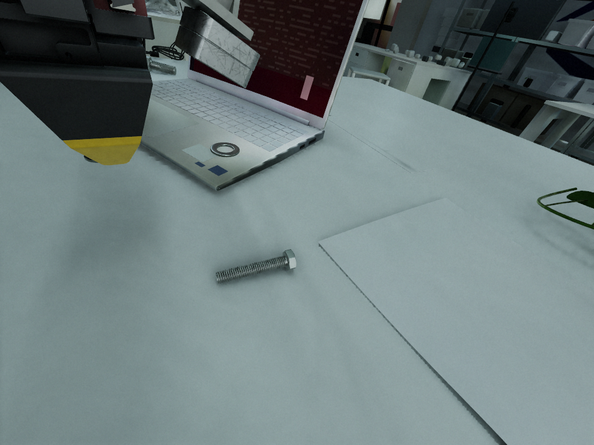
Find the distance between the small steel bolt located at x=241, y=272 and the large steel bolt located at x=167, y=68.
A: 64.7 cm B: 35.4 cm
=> A
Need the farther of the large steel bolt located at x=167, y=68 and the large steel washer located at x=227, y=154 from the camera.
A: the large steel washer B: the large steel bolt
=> B
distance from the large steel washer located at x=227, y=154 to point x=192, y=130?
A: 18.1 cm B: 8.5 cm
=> B
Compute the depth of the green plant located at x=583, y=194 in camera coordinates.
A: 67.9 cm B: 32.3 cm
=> B
